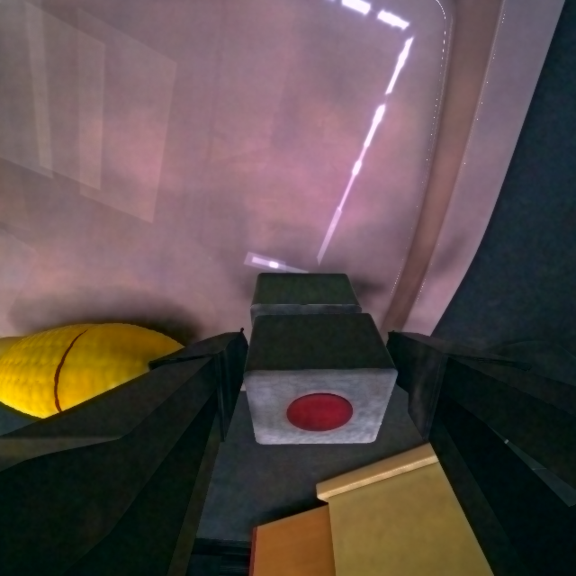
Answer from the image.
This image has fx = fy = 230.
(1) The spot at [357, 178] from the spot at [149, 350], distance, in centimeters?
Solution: It's about 9.7 centimeters.
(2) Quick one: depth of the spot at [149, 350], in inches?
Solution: Its depth is about 3.5 inches.
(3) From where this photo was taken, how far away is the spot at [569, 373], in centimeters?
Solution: That's 10.0 centimeters.
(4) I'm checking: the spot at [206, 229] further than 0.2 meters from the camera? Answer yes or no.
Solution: no
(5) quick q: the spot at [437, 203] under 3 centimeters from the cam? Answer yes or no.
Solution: no
